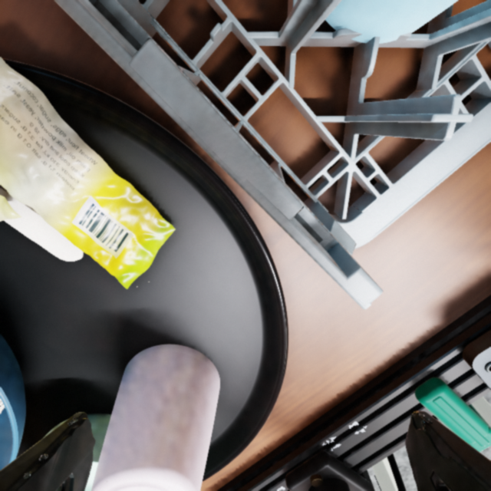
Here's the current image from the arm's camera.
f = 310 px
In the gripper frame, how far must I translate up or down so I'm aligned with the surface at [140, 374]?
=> 7.6 cm down
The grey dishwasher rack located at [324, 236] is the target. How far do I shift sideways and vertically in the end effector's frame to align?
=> 3.2 cm right, 3.8 cm up
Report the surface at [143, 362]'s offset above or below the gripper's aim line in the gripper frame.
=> 7.5 cm down
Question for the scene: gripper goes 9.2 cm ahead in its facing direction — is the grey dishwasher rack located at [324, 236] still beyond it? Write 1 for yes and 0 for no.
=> 0
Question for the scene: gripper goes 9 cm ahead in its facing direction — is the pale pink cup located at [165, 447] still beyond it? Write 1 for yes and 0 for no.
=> 0
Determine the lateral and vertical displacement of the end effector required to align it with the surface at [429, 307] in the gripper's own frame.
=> 13.9 cm right, 4.8 cm down
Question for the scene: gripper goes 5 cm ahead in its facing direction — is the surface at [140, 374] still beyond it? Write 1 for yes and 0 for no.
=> 1
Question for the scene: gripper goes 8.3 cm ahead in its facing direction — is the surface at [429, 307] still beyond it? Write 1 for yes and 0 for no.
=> 1
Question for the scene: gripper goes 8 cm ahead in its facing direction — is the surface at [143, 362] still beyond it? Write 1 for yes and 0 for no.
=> 1
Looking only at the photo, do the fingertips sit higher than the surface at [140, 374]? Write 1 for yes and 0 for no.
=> 0
